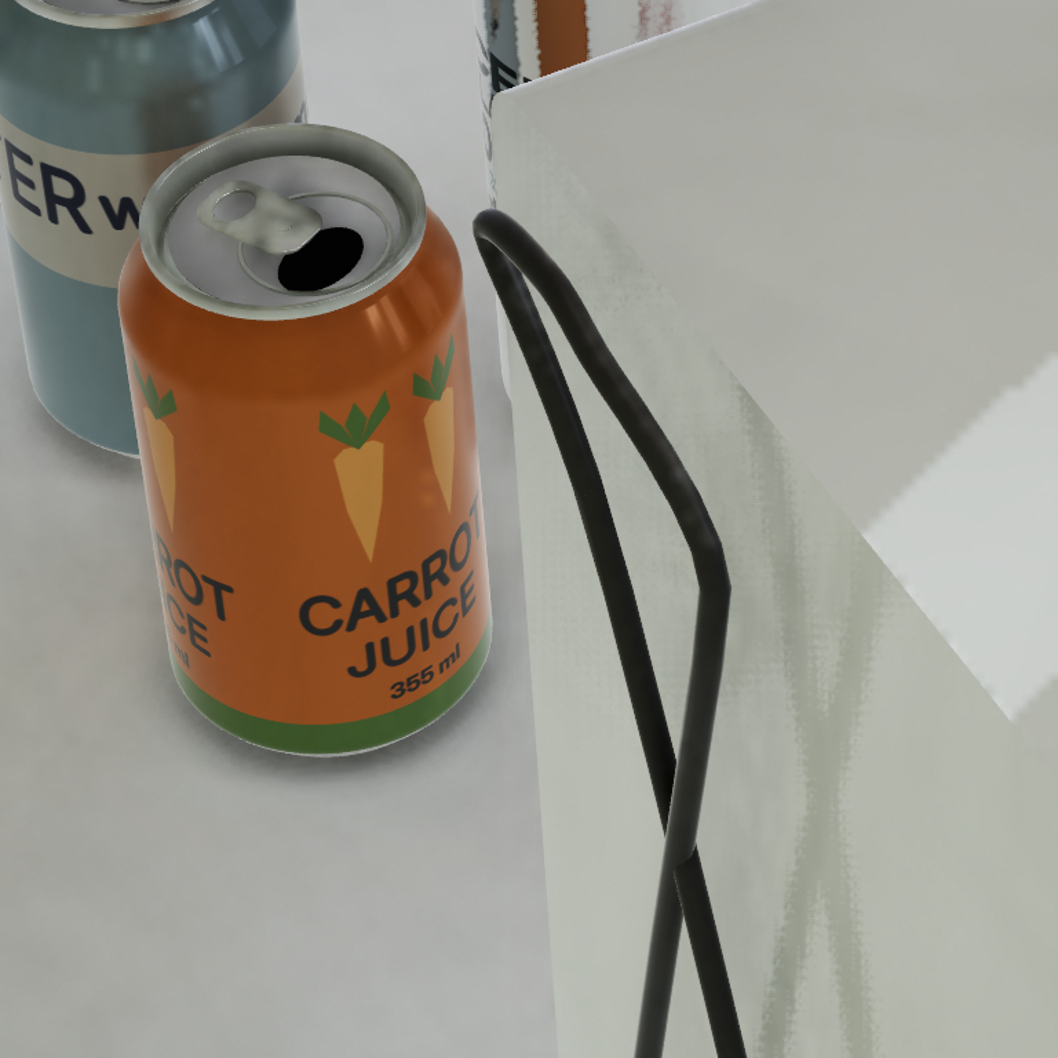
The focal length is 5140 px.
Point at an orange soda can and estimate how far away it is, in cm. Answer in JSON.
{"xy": [302, 299], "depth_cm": 95.8}
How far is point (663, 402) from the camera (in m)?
0.684
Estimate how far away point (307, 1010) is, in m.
0.989
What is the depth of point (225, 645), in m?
1.011
